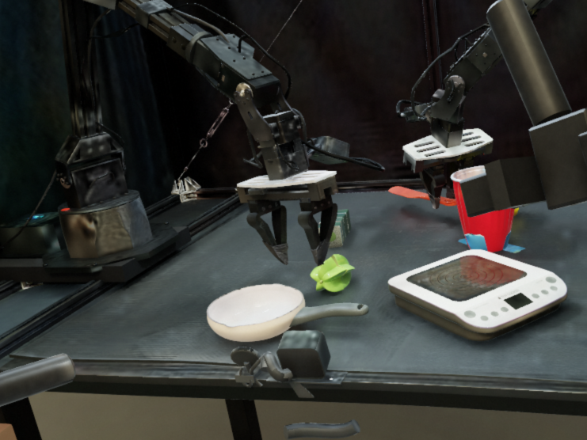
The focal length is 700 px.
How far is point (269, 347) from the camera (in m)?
0.817
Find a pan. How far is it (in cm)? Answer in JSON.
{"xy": [287, 309], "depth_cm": 89.4}
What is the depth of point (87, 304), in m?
1.021
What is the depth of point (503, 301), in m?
0.790
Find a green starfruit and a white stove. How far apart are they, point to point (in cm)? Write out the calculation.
Green starfruit: pixel (325, 276), depth ≈ 93.0 cm
White stove: pixel (455, 286), depth ≈ 83.8 cm
Gap in the image plane ≈ 16.5 cm
Depth gap = 93.0 − 83.8 = 9.2 cm
Straight-line distance = √(gap in the image plane² + depth gap²) = √(16.5² + 9.2²) = 18.9 cm
